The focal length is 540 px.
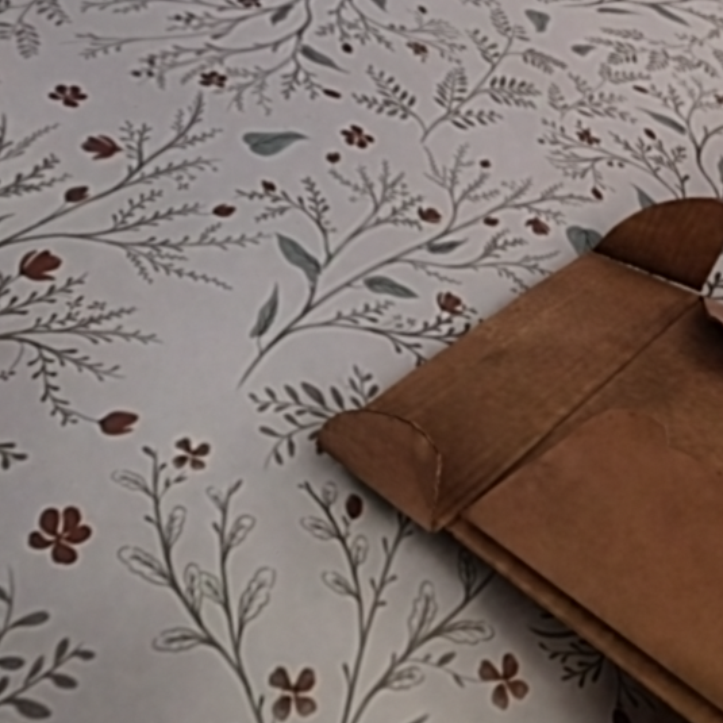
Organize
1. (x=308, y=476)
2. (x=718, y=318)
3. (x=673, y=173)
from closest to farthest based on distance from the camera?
1. (x=308, y=476)
2. (x=718, y=318)
3. (x=673, y=173)

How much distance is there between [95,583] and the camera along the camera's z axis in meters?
0.135

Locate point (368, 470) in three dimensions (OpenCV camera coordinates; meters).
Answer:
(0.000, 0.035, 0.165)

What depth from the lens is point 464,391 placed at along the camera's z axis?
0.669 feet

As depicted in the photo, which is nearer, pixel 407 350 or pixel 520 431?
pixel 520 431

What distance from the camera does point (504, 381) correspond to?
0.209 metres

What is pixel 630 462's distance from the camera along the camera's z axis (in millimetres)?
140

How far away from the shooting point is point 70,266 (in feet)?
0.632

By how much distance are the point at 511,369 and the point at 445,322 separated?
3.4cm

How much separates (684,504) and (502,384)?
0.081m

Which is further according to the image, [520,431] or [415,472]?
[520,431]

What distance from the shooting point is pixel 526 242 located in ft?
0.912

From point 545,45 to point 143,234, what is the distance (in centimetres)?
32.1

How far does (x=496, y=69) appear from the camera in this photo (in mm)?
368

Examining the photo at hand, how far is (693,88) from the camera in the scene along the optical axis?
1.385 ft

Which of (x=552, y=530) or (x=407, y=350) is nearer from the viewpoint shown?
(x=552, y=530)

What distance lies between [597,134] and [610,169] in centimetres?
3.2

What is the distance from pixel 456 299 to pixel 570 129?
17.0cm

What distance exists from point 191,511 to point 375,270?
13.1 centimetres

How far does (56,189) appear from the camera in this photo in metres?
0.212

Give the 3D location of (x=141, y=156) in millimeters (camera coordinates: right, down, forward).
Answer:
(-102, -92, 237)

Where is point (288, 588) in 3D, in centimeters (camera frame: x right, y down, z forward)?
(-2.3, 6.8, 15.2)

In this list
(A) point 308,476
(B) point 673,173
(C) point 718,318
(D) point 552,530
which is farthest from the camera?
(B) point 673,173
